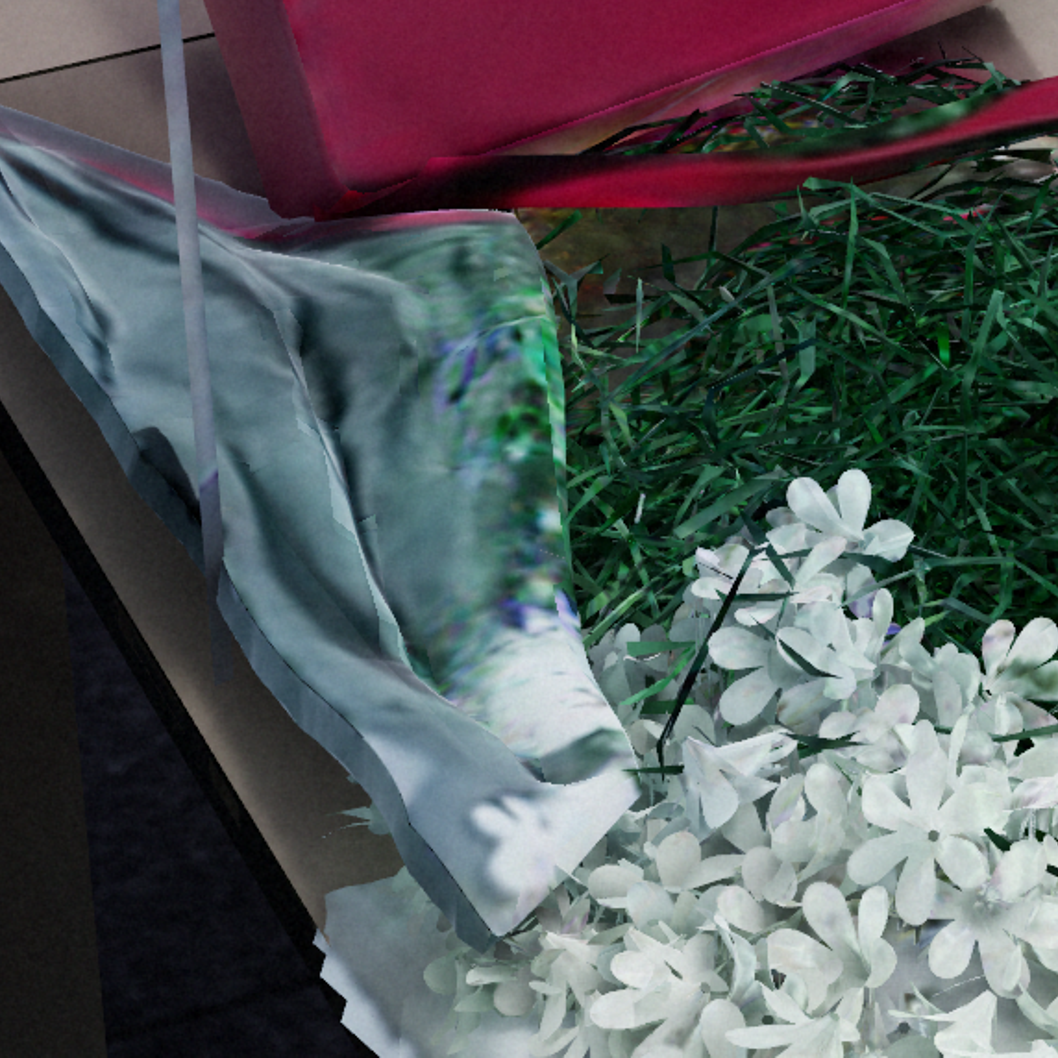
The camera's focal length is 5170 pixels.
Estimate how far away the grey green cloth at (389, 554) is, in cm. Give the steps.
True size ≈ 7.9 cm
Edge pixels: (218, 586), (565, 522)
Size in pixels = √((565 - 218)² + (586 - 522)²) = 353 px
Depth = focal length · true size / size in pixels = 5170 · 7.9 / 353 = 115.7 cm
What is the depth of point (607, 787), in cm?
104.3
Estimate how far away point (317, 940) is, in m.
1.102
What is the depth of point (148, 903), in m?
2.305
